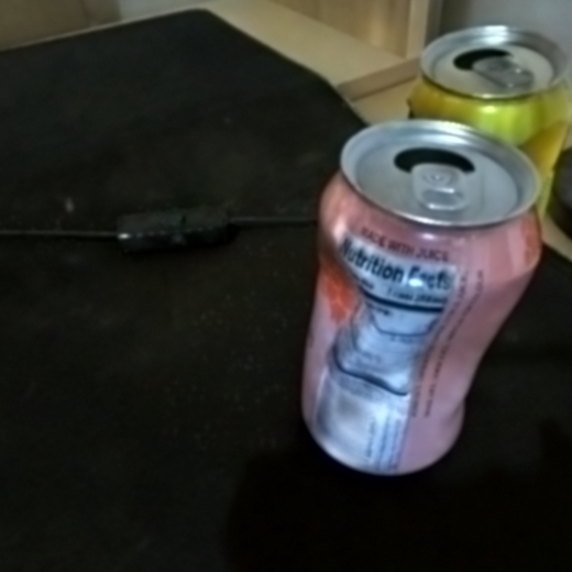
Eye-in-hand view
camera to the point at x=459, y=462 distance pls
Answer:
8.6 in
distance the pink soda can @ x=384, y=352 and the black inline switch @ x=152, y=226
Answer:
7.6 in
Which object has the greater depth, the pink soda can @ x=384, y=352 or the black inline switch @ x=152, y=226?
Answer:
The black inline switch
Next: the point at x=561, y=329 or the point at x=383, y=383, which is closer to the camera?
Answer:
The point at x=383, y=383
